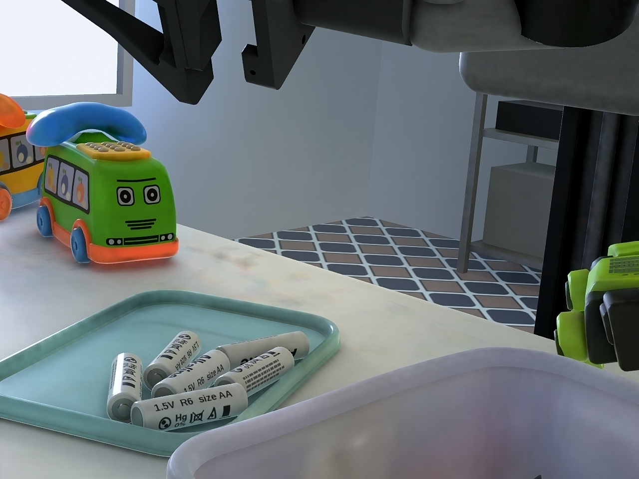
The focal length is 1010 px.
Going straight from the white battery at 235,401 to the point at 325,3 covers 17.0 cm.
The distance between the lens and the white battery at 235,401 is 43.1 cm.
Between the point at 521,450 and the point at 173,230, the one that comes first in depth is the point at 521,450.
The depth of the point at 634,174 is 82.7 cm.
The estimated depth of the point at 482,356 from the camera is 37.7 cm.
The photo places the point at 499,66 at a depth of 76.6 cm.
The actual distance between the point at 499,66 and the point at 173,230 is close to 28.2 cm.
